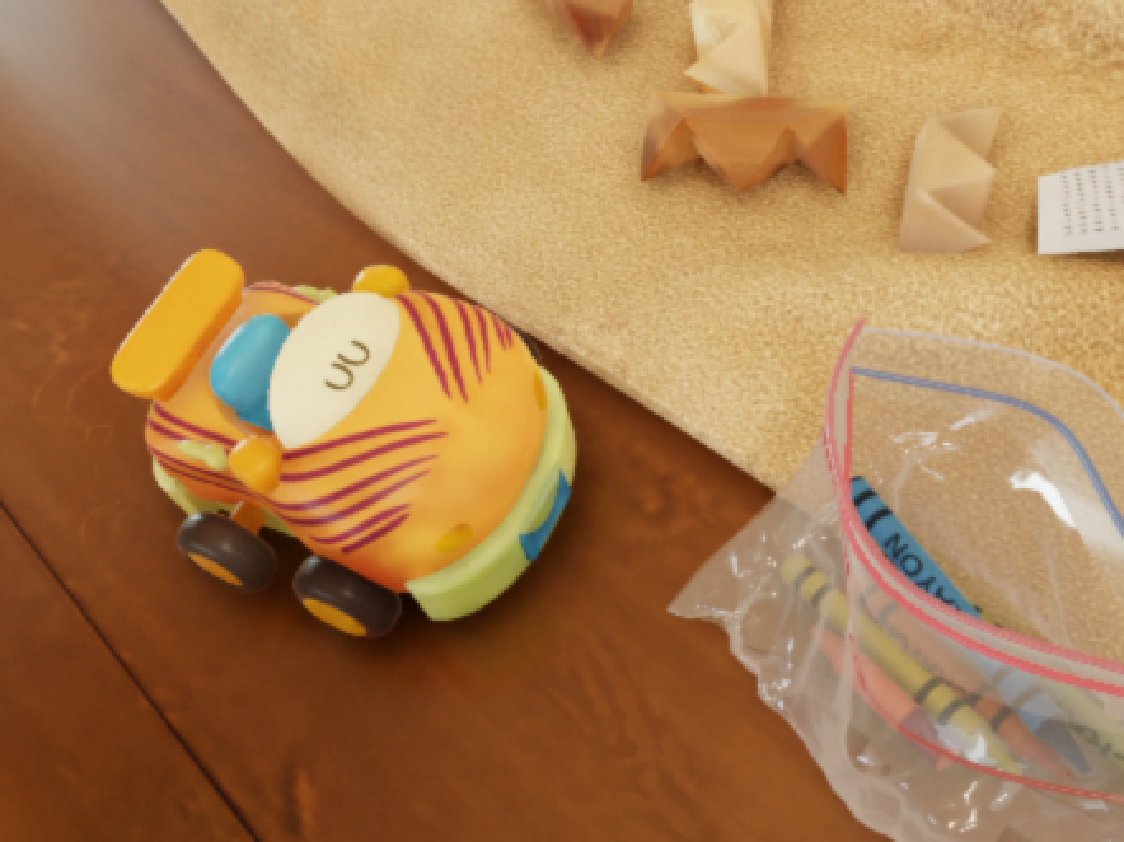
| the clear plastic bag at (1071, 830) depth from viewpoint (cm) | 22 |
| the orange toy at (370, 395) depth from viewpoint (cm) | 31 |
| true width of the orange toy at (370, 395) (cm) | 13 |
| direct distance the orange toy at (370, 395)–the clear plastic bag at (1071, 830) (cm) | 18 |
